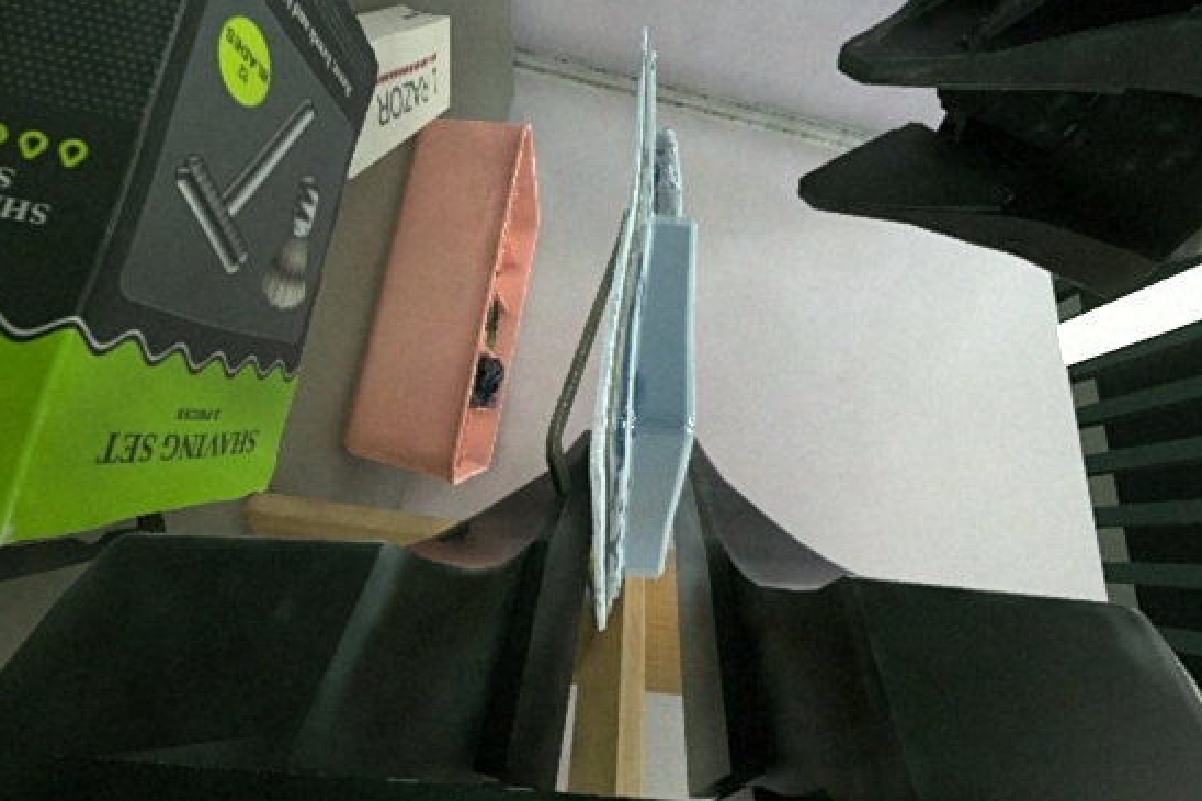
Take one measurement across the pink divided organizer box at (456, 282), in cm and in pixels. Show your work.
Actual size ≈ 28.3 cm
Edge pixels: (411, 469), (496, 123)
Size in pixels = √((496 - 411)² + (469 - 123)²) = 356 px
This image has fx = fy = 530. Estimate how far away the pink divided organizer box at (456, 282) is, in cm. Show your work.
Depth = focal length × actual size / size in pixels = 530 × 28.3 / 356 = 42.1 cm
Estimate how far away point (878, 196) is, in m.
0.189
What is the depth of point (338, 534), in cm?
29.5
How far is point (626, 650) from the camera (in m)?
0.269
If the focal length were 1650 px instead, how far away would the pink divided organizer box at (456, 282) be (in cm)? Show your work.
Depth = focal length × actual size / size in pixels = 1650 × 28.3 / 356 = 131.2 cm
